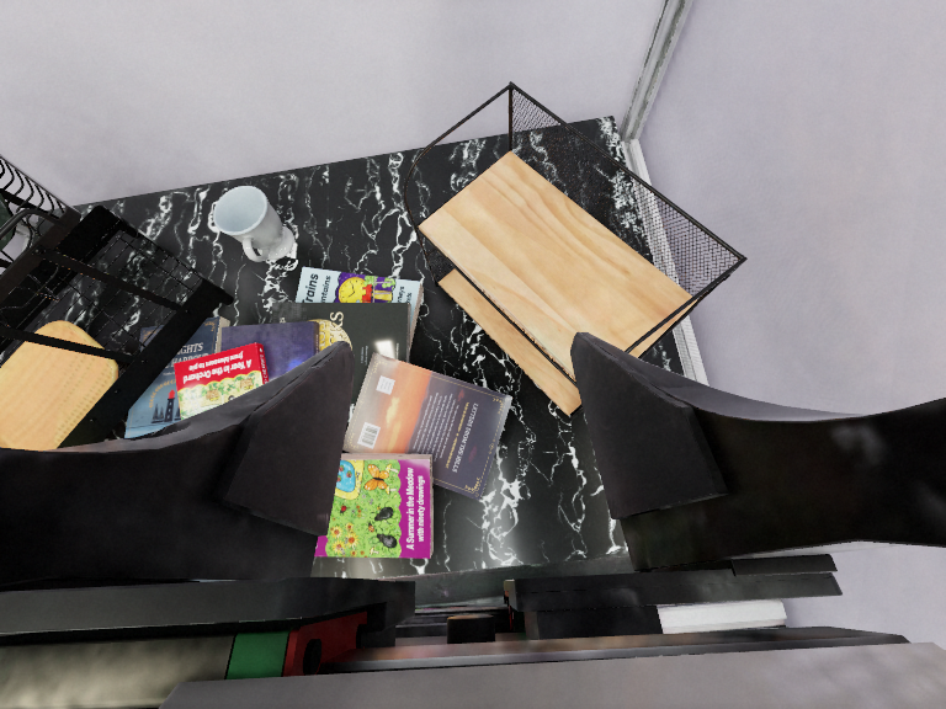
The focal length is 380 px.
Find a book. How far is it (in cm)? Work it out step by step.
Location: (457, 427)
Edge pixels: (356, 403), (496, 448)
Size in the image = sqrt((496 - 356)**2 + (448 - 403)**2) = 147 px
Actual size ~ 20.8 cm
Distance from the camera = focal length * actual size / size in the image = 380 * 20.8 / 147 = 53.8 cm
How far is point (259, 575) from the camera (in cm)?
8.8
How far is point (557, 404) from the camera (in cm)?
53.4
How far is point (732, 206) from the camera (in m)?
0.492
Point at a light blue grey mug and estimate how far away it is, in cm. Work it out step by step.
Location: (262, 229)
Edge pixels: (235, 238), (274, 210)
Size in the image = sqrt((274 - 235)**2 + (238 - 210)**2) = 48 px
Actual size ~ 7.4 cm
Distance from the camera = focal length * actual size / size in the image = 380 * 7.4 / 48 = 58.6 cm
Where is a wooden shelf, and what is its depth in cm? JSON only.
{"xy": [530, 243], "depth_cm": 43.8}
